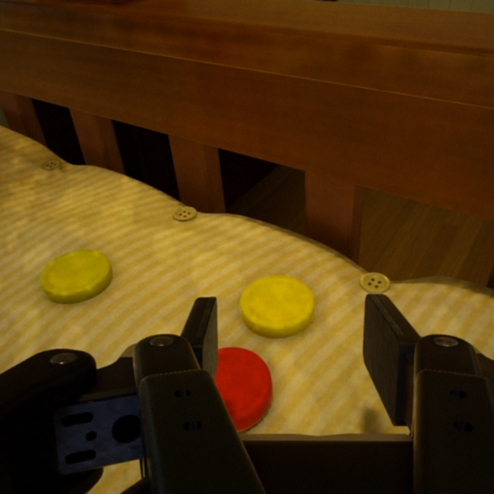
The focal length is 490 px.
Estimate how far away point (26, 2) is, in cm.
28.5
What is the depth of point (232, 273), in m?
0.234
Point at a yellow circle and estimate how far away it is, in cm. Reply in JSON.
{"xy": [286, 307], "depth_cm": 20.6}
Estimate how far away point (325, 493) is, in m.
0.062
